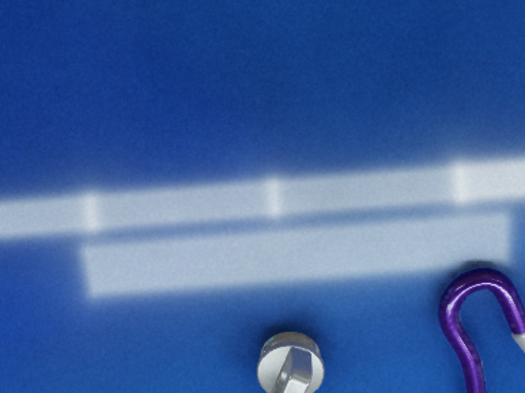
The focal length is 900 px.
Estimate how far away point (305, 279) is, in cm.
14.6
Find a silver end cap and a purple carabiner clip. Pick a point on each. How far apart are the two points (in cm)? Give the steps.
Silver end cap: at (295, 361), depth ≈ 14.2 cm
Purple carabiner clip: at (514, 314), depth ≈ 14.5 cm
Offset in the image plane ≈ 3.6 cm
Depth offset = 14.5 - 14.2 = 0.3 cm
Total distance = sqrt(offset in the image plane^2 + depth offset^2) = sqrt(3.6^2 + 0.3^2) = 3.6 cm
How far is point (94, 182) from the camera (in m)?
0.139
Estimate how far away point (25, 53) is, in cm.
13.0
